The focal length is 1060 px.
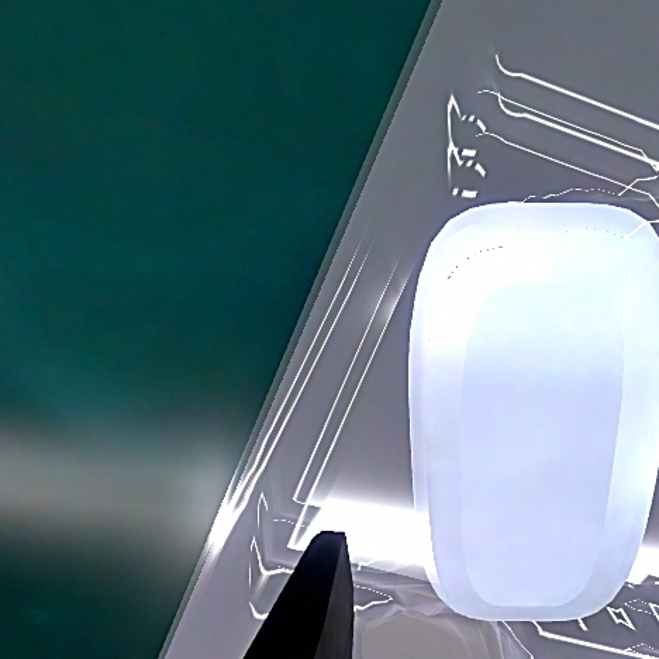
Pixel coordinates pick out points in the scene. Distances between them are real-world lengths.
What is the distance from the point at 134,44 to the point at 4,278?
0.130 ft

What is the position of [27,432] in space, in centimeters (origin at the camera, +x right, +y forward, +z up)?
(-4.3, 16.1, -1.5)

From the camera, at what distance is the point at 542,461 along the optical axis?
123 mm

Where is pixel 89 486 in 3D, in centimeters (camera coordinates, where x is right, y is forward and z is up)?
(-3.6, 16.8, -2.4)

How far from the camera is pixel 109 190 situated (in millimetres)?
131

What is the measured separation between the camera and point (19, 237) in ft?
0.449

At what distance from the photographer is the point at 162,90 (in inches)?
4.75

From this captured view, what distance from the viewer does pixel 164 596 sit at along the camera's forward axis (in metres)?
0.187

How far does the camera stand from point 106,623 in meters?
0.194

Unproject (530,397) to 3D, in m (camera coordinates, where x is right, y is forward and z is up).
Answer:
(0.022, 0.116, -0.008)

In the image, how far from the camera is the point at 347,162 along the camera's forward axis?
124 mm

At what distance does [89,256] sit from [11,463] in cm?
4.4

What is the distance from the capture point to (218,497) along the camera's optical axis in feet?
0.550

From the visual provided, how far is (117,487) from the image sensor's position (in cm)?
16.8

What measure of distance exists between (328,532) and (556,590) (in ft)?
0.133
